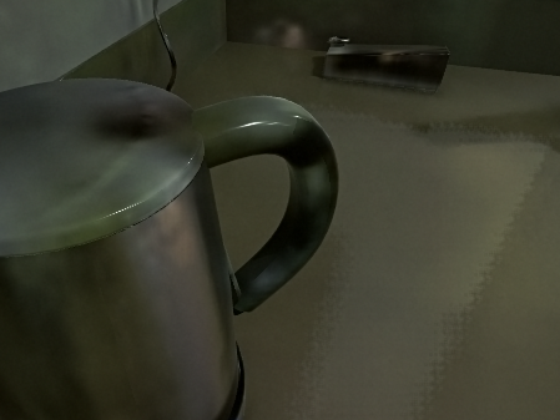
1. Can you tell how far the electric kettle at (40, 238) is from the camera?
about 13.5 centimetres
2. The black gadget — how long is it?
about 16.6 centimetres
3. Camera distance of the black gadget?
about 67.2 centimetres
